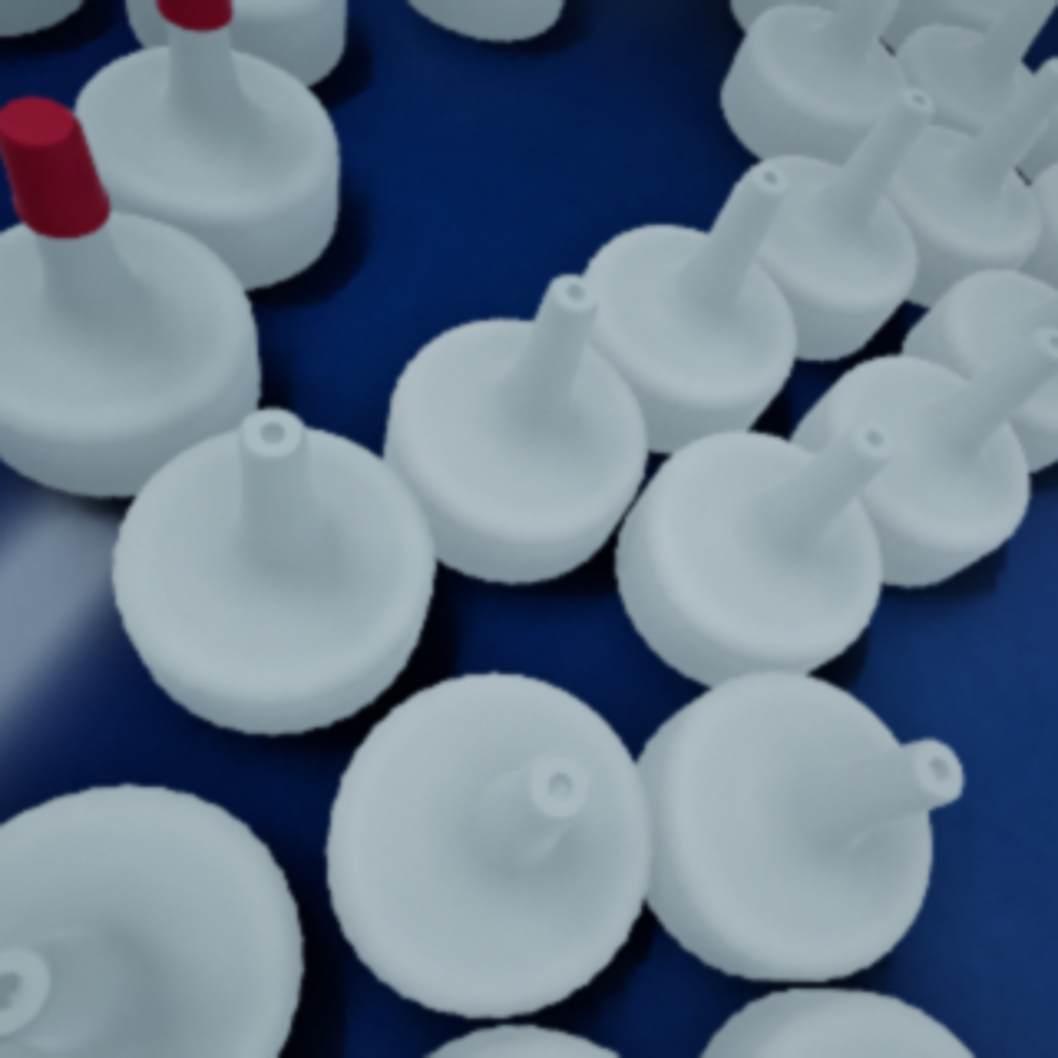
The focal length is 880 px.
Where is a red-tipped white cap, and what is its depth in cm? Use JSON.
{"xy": [47, 362], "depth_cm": 9.4}
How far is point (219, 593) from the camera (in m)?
0.088
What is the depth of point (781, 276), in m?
0.133
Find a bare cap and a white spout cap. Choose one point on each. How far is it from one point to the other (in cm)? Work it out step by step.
Bare cap: at (735, 563), depth: about 10.6 cm
White spout cap: at (295, 596), depth: about 8.9 cm
Offset across the image: about 4.8 cm
Depth offset = 10.6 - 8.9 = 1.7 cm
Straight-line distance = sqrt(offset across the image^2 + depth offset^2) = sqrt(4.8^2 + 1.7^2) = 5.1 cm
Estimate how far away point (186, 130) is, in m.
0.111
